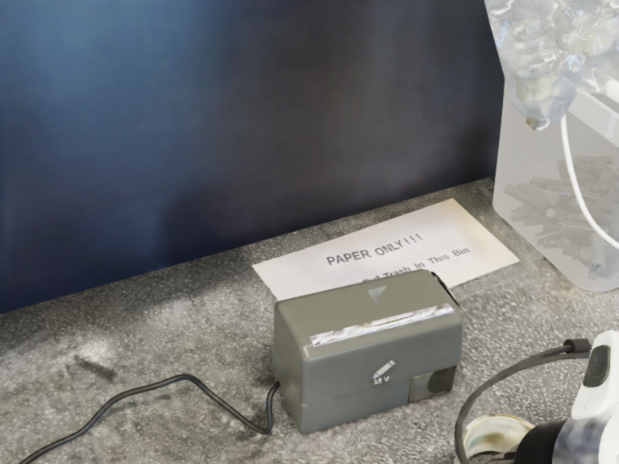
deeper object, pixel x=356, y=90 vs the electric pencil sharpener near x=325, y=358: pixel x=356, y=90
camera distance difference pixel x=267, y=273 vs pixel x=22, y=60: 21.4cm
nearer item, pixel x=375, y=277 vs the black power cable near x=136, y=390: the black power cable near x=136, y=390
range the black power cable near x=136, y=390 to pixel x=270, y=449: 12.9cm
